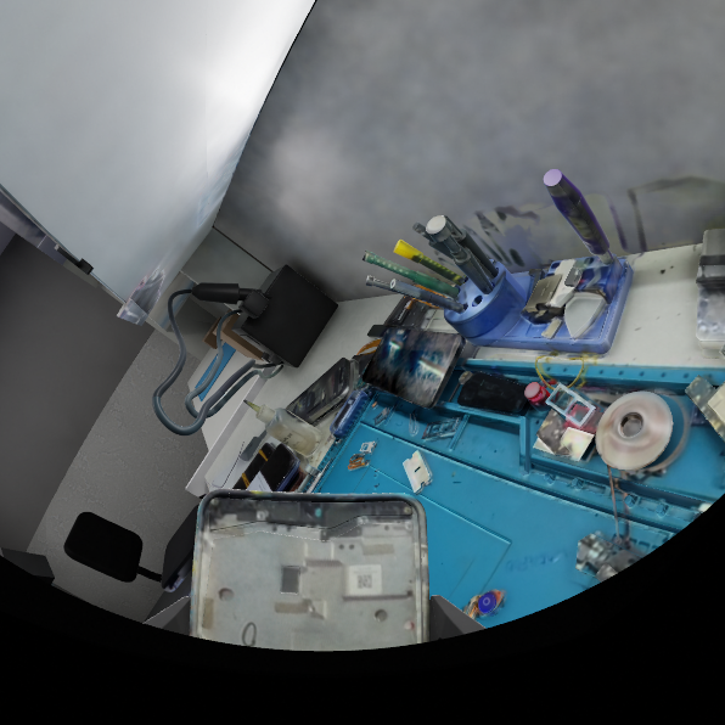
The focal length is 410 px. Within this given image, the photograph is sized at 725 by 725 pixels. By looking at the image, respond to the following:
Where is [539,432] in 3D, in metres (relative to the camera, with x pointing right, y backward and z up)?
(0.117, -0.250, -0.047)

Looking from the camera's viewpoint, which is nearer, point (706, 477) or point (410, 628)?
point (410, 628)

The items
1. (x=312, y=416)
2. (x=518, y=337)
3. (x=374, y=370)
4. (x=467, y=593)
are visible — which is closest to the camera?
(x=467, y=593)

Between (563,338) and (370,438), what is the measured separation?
0.755 ft

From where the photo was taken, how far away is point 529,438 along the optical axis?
266 millimetres

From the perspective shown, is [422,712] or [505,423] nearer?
[422,712]

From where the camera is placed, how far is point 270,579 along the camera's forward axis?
0.12m

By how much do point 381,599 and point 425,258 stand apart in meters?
0.30

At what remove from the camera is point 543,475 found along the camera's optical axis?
0.790ft

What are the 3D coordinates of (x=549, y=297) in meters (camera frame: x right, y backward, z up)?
(0.144, -0.287, 0.047)

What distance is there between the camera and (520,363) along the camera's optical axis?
1.004ft

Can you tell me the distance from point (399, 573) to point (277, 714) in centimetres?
11.9

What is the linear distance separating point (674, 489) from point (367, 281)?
0.910ft

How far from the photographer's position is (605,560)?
0.17 metres

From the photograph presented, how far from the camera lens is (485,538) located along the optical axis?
0.806 ft

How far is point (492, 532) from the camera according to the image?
0.804 ft

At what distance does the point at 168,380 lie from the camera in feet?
1.01
